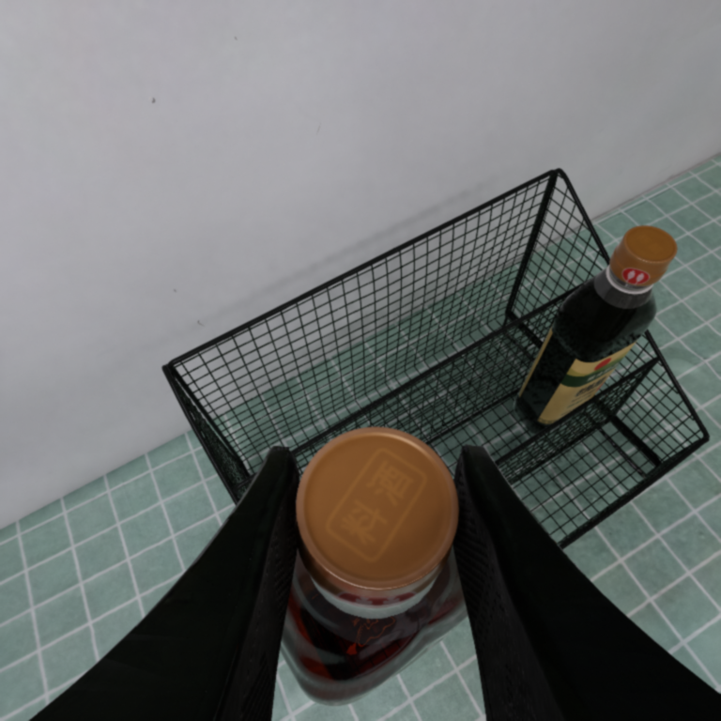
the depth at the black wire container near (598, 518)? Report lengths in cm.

38.6 centimeters

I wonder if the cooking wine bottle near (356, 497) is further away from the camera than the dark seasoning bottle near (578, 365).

no

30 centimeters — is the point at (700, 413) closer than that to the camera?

no

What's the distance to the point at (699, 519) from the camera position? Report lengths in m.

0.496 meters

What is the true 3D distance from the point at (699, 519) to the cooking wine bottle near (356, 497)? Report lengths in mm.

537 millimeters

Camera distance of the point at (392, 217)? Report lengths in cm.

48.0 centimeters

